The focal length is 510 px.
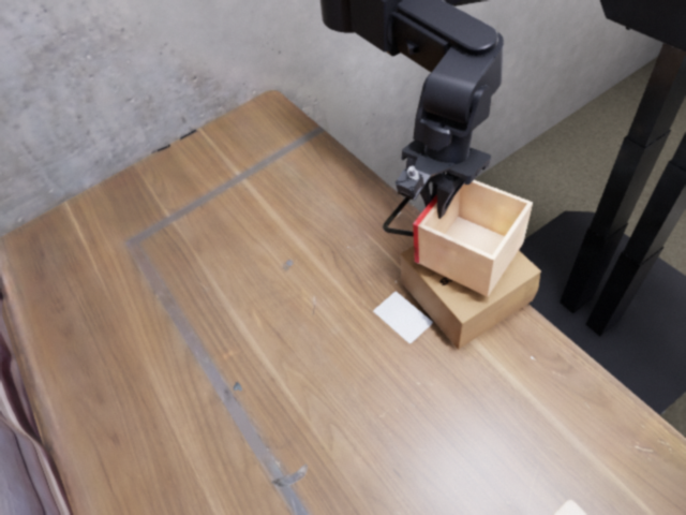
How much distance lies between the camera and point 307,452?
73.4cm

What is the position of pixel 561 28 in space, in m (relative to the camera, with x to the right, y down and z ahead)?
(0.796, -0.835, 1.845)

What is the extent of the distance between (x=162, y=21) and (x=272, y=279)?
1.913ft

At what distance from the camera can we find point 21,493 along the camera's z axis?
62.0 centimetres

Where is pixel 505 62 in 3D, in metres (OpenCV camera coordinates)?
(0.572, -0.685, 1.779)

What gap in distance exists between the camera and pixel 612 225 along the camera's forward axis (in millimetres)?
1161

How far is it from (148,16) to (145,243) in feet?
1.48

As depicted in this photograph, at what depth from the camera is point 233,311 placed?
2.941 feet

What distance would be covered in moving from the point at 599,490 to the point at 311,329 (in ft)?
1.54

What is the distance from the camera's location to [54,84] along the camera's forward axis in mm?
987

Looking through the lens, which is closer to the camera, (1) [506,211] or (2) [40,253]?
(1) [506,211]

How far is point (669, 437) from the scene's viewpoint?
2.217 ft

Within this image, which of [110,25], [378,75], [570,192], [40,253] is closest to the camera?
[110,25]

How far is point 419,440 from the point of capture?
2.365 feet

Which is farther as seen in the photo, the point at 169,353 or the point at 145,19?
the point at 145,19

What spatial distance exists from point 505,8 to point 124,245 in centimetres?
135.4

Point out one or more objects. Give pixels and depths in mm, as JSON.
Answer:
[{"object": "wooden drawer", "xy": [486, 231], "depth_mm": 777}, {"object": "white card", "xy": [416, 322], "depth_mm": 828}]

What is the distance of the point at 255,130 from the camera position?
3.887 feet
